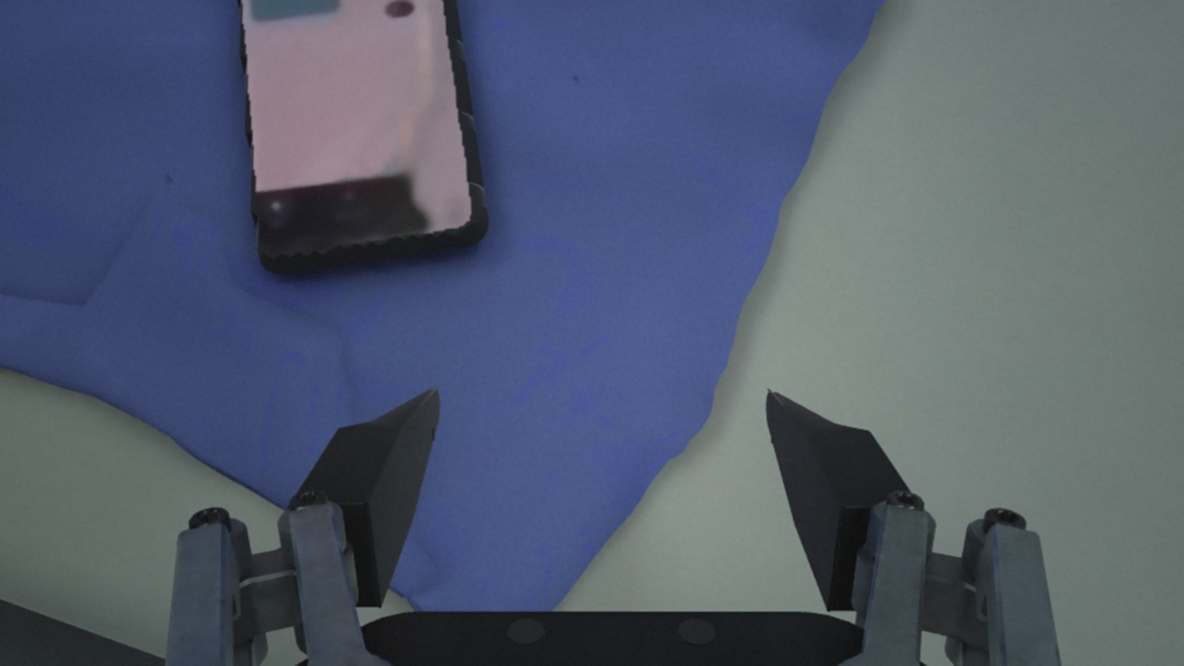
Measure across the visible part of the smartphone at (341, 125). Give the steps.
Physical span ≈ 7.4 cm
Opposite edges: (247, 139), (471, 106)
Span in the image = sqrt((471 - 247)^2 + (139 - 106)^2) = 226 px
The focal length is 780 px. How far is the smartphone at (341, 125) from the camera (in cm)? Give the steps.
Distance = focal length * physical span / span in the image = 780 * 7.4 / 226 = 25.5 cm
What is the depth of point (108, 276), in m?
0.261
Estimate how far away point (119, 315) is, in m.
0.259
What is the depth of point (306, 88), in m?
0.260
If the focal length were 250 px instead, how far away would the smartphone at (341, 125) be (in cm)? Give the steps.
Distance = focal length * physical span / span in the image = 250 * 7.4 / 226 = 8.2 cm
